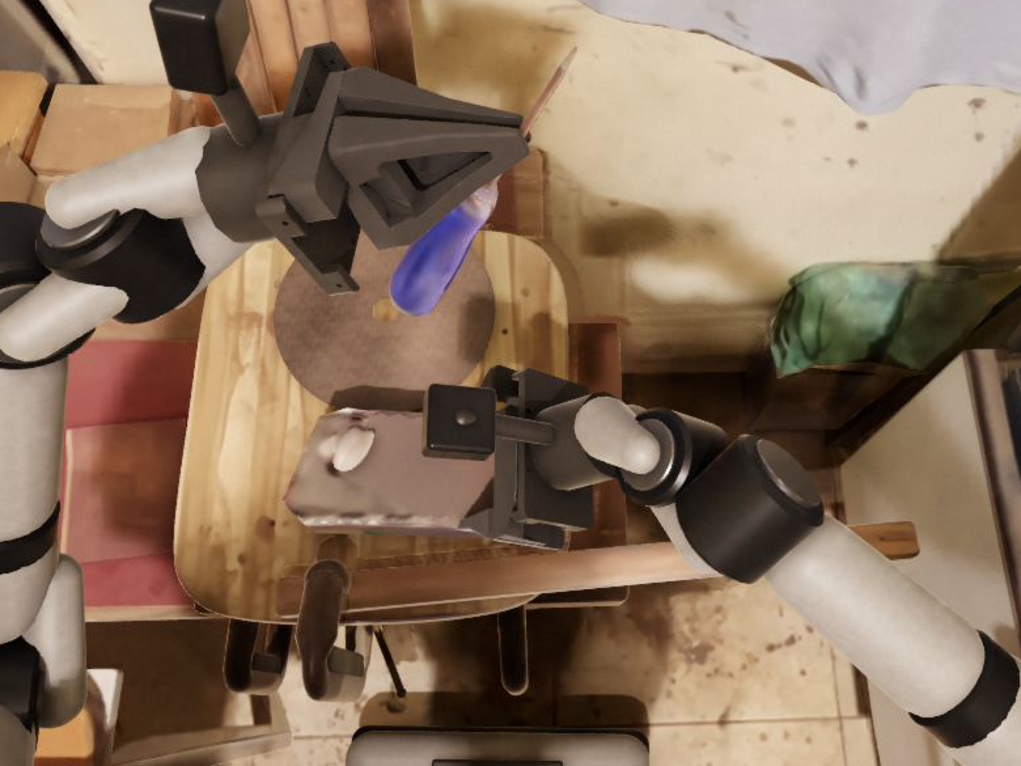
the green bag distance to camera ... 145 cm.
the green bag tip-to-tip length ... 33 cm.
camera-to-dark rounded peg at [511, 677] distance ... 83 cm.
